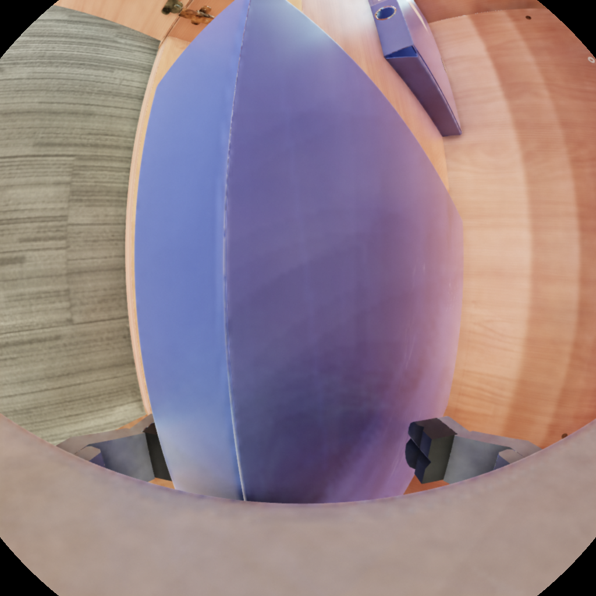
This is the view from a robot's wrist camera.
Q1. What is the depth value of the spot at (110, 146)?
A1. ~38.2 centimeters

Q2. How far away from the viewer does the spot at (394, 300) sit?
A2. ~7.5 centimeters

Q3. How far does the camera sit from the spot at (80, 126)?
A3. ~32.0 centimeters

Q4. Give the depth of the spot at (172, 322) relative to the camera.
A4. ~4.0 centimeters

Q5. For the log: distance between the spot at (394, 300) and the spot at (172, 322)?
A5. ~6.0 centimeters

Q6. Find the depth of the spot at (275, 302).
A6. ~3.7 centimeters

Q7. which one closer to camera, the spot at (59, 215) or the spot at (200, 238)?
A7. the spot at (200, 238)

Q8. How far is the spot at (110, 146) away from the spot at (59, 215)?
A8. ~17.5 centimeters

